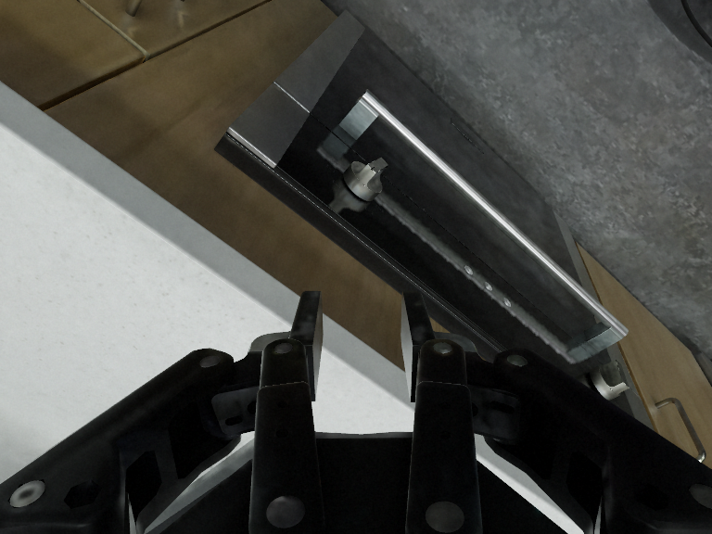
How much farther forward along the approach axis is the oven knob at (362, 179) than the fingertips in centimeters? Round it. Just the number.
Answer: 27
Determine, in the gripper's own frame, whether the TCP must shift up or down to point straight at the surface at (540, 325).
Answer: down
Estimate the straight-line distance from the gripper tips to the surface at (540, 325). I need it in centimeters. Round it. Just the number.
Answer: 43
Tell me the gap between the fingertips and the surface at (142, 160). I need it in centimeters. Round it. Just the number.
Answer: 22
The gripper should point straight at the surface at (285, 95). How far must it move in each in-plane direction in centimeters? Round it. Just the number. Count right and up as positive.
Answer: [-7, +6]
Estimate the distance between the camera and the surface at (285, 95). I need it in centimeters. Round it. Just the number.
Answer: 47
